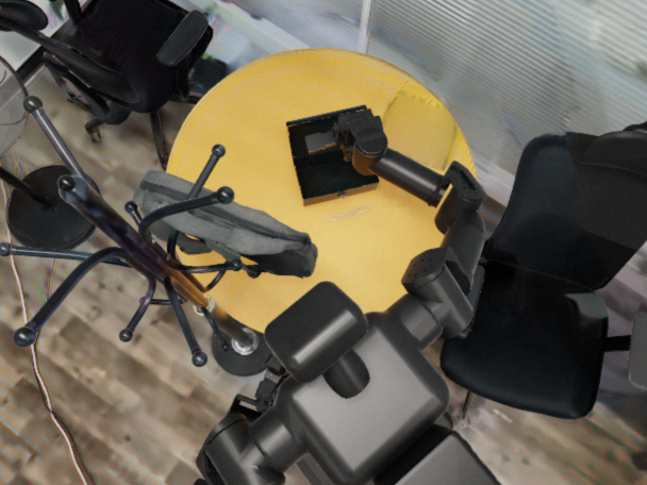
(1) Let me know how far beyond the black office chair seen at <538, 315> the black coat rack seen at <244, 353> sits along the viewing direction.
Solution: 0.41 metres.
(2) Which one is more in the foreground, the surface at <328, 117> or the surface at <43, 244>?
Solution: The surface at <328, 117>.
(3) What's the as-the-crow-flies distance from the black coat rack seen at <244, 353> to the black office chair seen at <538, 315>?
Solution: 1.18 metres.
